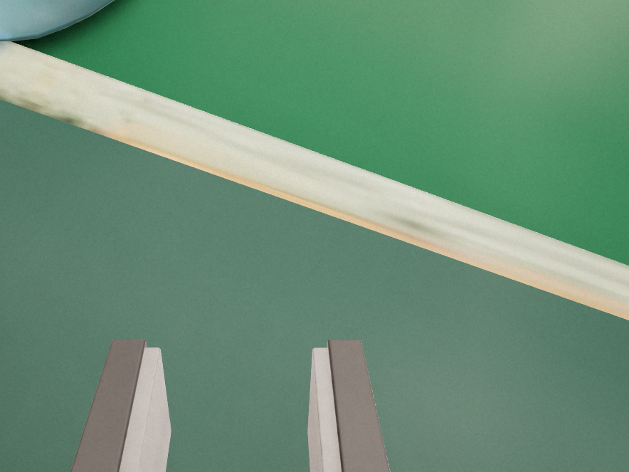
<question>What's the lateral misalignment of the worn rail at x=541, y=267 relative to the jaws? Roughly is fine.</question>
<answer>right: 6 in</answer>
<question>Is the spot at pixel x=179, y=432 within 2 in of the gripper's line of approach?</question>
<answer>no</answer>
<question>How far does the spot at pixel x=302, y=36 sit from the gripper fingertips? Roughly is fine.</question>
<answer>13 in</answer>
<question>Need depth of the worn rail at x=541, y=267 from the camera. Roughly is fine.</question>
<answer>14 in</answer>
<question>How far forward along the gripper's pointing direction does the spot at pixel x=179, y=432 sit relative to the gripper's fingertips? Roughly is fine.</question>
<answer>3 in</answer>
